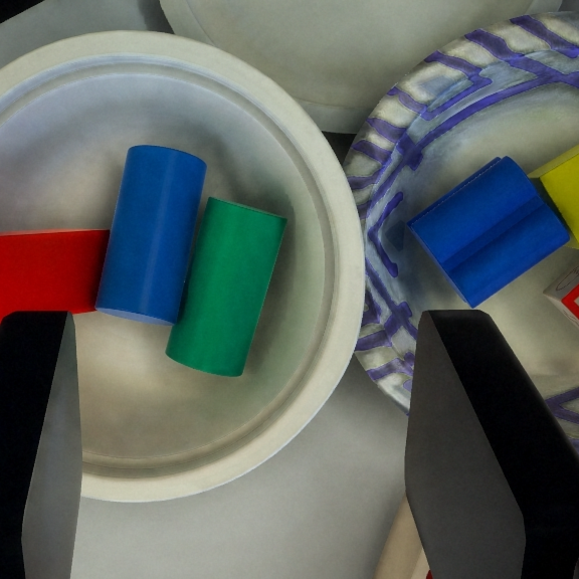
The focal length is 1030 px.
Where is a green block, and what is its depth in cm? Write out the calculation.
Pixel: (229, 253)
Edge pixels: (201, 370), (248, 206)
Size in pixels = √((248 − 201)² + (370 − 206)²) = 171 px
Real size ≈ 5.9 cm
Depth = focal length × real size ÷ size in pixels = 1030 × 5.9 ÷ 171 = 35.5 cm
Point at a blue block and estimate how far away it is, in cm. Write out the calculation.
Pixel: (147, 265)
Edge pixels: (134, 320), (170, 147)
Size in pixels = √((170 − 134)² + (320 − 147)²) = 177 px
Real size ≈ 6.1 cm
Depth = focal length × real size ÷ size in pixels = 1030 × 6.1 ÷ 177 = 35.5 cm
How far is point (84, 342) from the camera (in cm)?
39.6
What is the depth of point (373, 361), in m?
0.350
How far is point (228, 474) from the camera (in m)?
0.339
